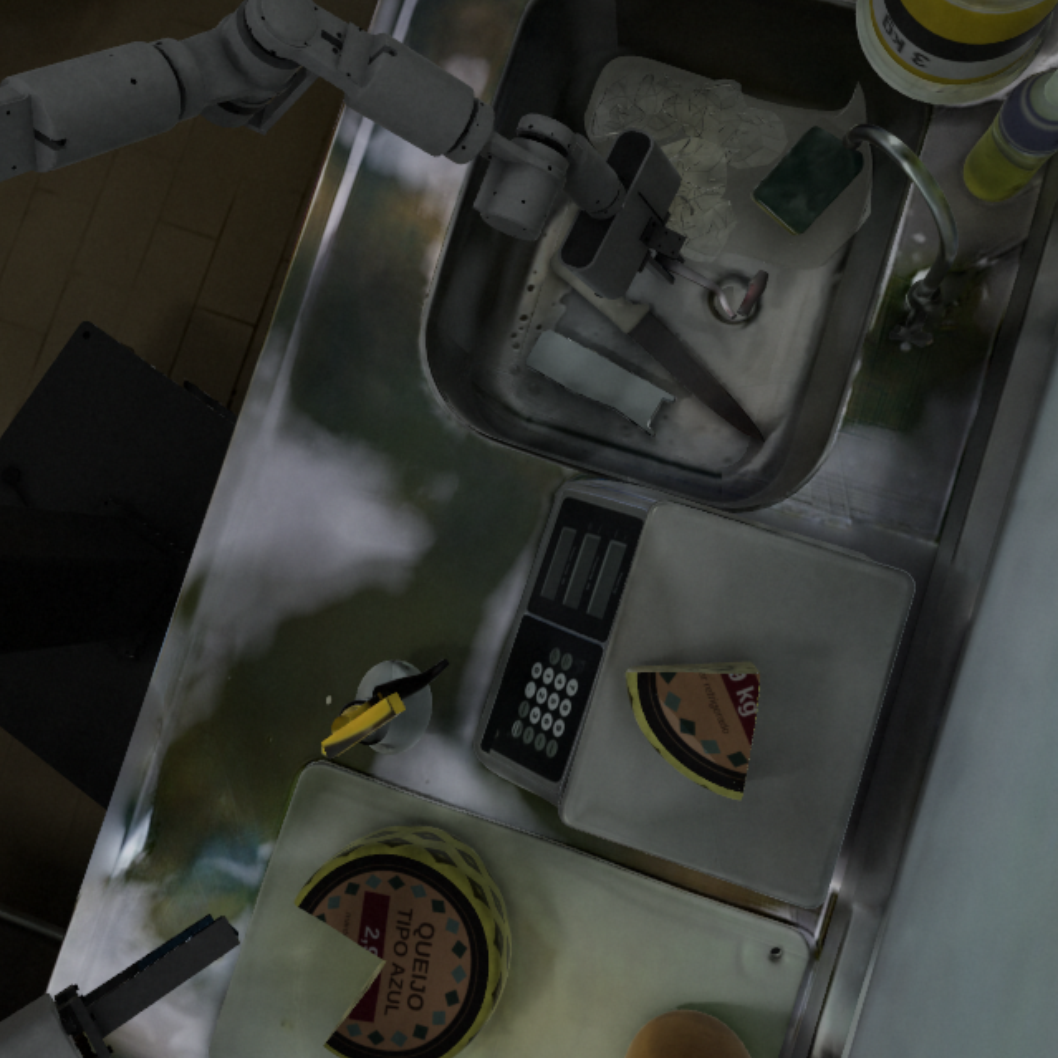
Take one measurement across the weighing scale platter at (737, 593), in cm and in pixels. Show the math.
Physical span ≈ 28.7 cm
Edges: (687, 867), (788, 534)
Span in pixels = √((788 - 687)² + (867 - 534)²) = 348 px
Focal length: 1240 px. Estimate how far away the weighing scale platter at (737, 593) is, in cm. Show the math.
Depth = focal length · physical span / span in pixels = 1240 · 28.7 / 348 = 102.3 cm
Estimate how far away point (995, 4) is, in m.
1.041
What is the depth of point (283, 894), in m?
1.202
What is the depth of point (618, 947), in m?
1.160
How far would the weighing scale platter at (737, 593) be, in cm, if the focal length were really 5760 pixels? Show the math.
Depth = focal length · physical span / span in pixels = 5760 · 28.7 / 348 = 475.0 cm
